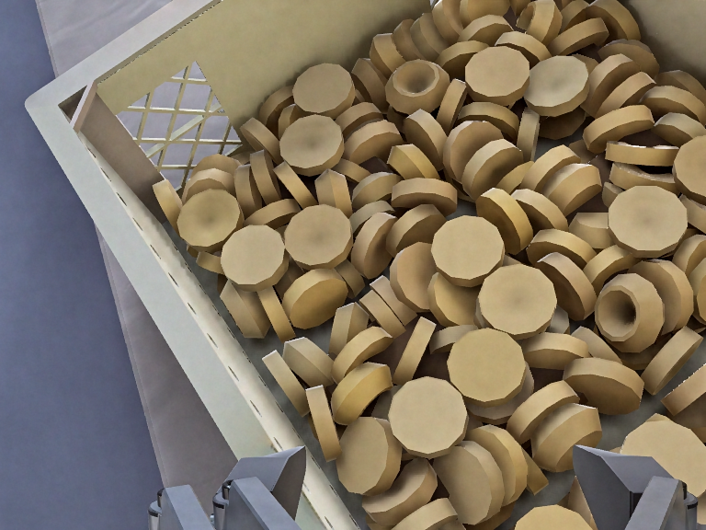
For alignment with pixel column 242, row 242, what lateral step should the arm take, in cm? 10.0 centimetres to the left, roughly.
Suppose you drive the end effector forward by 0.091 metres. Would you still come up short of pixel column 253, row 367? yep
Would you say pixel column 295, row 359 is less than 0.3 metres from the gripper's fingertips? yep
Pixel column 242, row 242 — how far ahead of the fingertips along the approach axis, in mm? Roughly 199 millimetres ahead of the tips.
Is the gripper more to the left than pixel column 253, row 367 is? nope
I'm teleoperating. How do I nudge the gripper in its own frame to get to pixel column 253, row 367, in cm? Move 9.6 centimetres to the left, 2.0 centimetres down and 20.5 centimetres forward.
